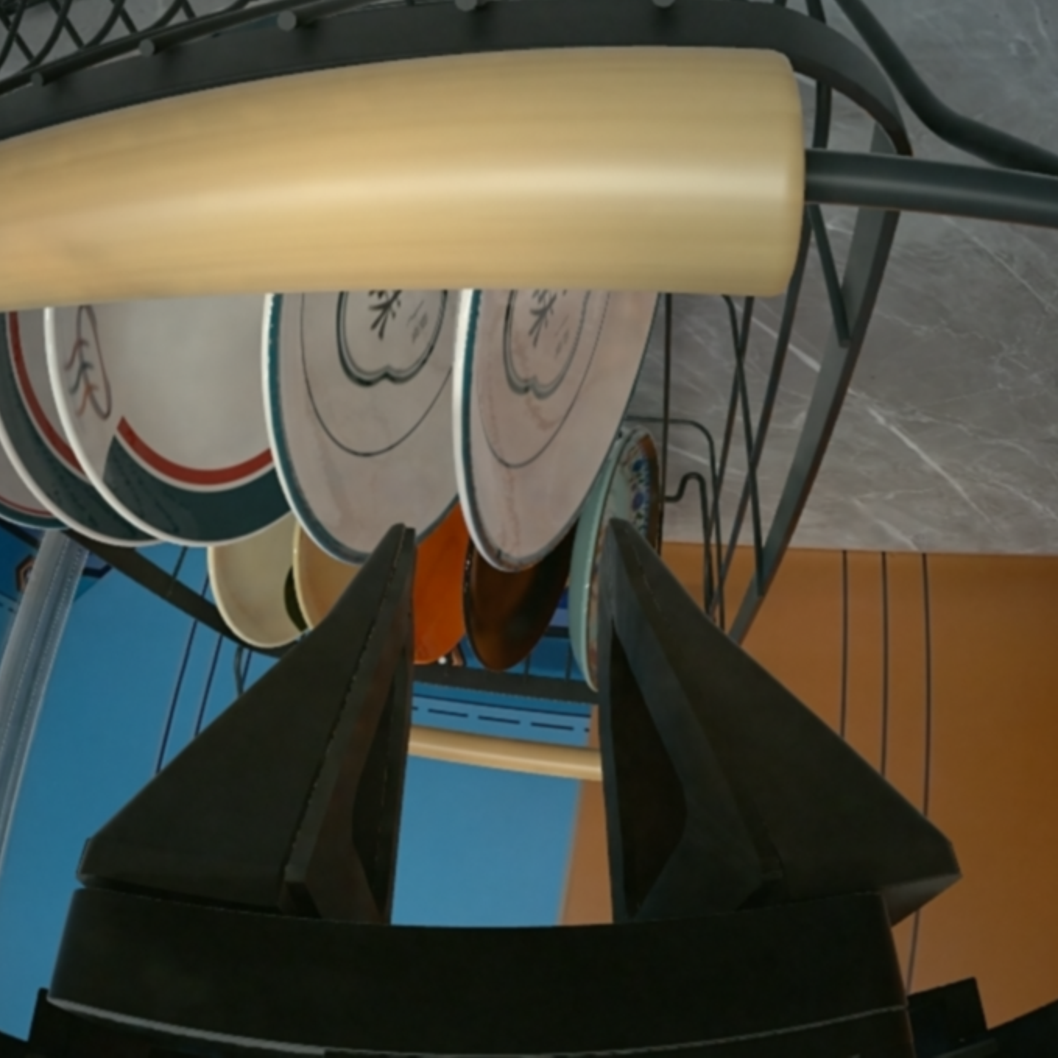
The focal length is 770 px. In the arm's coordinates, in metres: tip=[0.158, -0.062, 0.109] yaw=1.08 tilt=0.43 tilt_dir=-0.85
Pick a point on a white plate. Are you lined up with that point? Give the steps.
White plate: pixel (547, 460)
Spot straight below the gripper: (579, 73)
Offset right in the image ≈ 0.005 m (measured in the arm's xy plane; from this camera angle, the point appears left of the landing spot)
Offset up in the image ≈ -0.109 m
Image right, in the arm's axes = (cos(yaw), sin(yaw)) = (cos(1.08), sin(1.08)) = (0.471, 0.882)
Image up, in the arm's axes = (-sin(yaw), cos(yaw)) = (-0.882, 0.471)
Move = offset right × image right + offset up × image up = 0.005 × (0.471, 0.882) + (-0.109) × (-0.882, 0.471) = (0.098, -0.047) m
Goal = tip + move = (0.158, -0.062) + (0.098, -0.047) = (0.256, -0.109) m
Length of the move = √(0.098² + (-0.047)²) = 0.109 m
Lined up (within 0.02 m)? 0.109 ≥ 0.02, so no
